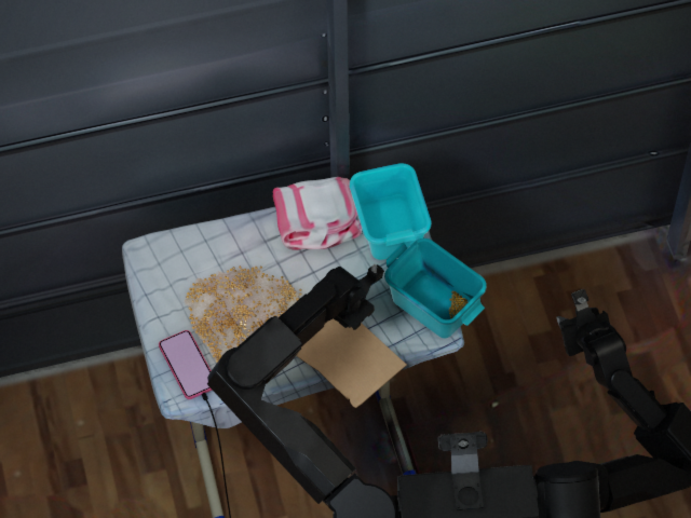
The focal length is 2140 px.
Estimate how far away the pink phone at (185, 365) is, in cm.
458.6
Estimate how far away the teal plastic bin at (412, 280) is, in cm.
466.7
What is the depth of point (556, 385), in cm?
539.4
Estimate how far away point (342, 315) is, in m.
4.40
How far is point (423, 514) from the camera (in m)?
4.08
